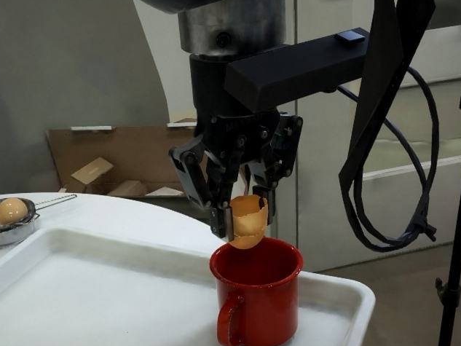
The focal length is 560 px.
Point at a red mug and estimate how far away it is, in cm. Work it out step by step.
Pixel: (258, 307)
Endpoints: (217, 298), (298, 289)
Size in pixels = √((298 - 217)² + (298 - 289)²) = 81 px
Physical size ≈ 7.9 cm
Depth = focal length · physical size / size in pixels = 560 · 7.9 / 81 = 54.6 cm
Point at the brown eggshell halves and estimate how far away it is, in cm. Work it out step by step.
Pixel: (237, 242)
Endpoints: (231, 245), (265, 231)
Size in pixels = √((265 - 231)² + (245 - 231)²) = 37 px
Physical size ≈ 3.4 cm
Depth = focal length · physical size / size in pixels = 560 · 3.4 / 37 = 51.5 cm
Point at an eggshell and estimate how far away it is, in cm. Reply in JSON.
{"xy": [246, 209], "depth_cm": 55.5}
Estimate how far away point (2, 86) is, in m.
1.196
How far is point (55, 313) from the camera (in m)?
0.647
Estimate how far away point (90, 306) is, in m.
0.653
